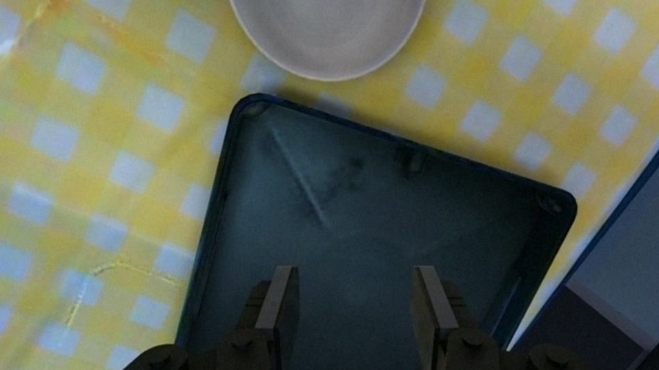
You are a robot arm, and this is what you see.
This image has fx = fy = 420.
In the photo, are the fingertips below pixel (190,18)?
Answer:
Yes.
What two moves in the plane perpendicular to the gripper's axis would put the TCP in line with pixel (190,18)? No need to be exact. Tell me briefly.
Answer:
It's 11 cm to the left and 10 cm up.
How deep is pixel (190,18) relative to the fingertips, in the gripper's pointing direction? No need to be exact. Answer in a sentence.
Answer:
The forward distance from the fingertips along the gripper's pointing direction to pixel (190,18) is 19 cm.
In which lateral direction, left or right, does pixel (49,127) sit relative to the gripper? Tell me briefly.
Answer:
In this image, pixel (49,127) sits on the gripper's left.
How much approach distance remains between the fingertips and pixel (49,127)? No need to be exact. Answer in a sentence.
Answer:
Moving straight along its axis, the tool tip reaches the level of pixel (49,127) after 17 cm.
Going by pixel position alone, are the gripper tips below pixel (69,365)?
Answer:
No.
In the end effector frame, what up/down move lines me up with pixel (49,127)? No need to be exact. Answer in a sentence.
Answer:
In the wrist view, the vertical jog that puts the tool tip in line with pixel (49,127) is 3 cm up.
